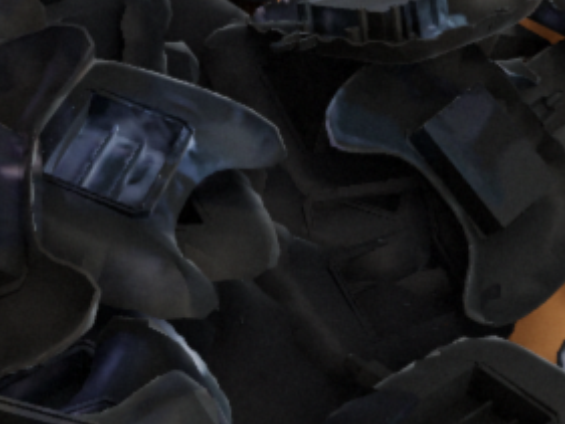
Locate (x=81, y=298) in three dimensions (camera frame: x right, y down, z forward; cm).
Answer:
(-6.2, 2.7, 45.6)

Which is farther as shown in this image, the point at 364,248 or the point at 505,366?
the point at 364,248

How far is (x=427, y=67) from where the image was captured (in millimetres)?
656

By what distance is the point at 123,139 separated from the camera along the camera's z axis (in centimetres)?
55.3

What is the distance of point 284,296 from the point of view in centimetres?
58.9

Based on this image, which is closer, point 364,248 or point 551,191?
point 364,248

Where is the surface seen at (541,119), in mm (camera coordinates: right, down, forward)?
(112, -40, 661)

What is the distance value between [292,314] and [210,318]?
0.059 m

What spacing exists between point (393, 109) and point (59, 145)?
0.174 meters

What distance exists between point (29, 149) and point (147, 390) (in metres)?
0.100

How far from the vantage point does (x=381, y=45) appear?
1.989ft

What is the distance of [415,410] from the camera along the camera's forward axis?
1.789 ft

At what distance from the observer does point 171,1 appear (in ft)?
2.241

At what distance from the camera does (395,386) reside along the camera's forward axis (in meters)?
0.547

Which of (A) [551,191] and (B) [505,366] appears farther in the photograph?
(A) [551,191]

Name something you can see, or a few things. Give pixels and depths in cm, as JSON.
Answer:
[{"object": "black casing", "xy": [473, 133], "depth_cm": 63.2}]

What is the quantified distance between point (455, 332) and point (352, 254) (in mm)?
52

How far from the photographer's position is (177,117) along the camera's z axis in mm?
545
